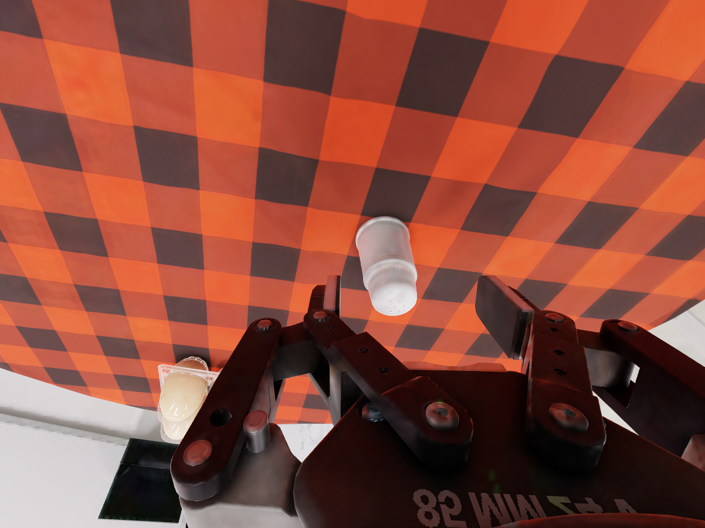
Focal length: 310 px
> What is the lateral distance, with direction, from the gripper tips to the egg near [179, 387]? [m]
left 0.199 m
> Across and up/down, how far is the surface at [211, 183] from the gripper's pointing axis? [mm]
left 130 mm, then up 43 mm
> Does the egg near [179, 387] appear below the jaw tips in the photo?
yes
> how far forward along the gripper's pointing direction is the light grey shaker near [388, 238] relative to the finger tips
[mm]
61 mm
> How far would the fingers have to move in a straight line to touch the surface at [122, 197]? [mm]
216 mm
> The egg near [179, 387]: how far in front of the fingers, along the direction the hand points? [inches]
3.9 in
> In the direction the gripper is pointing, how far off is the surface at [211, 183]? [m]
0.073 m
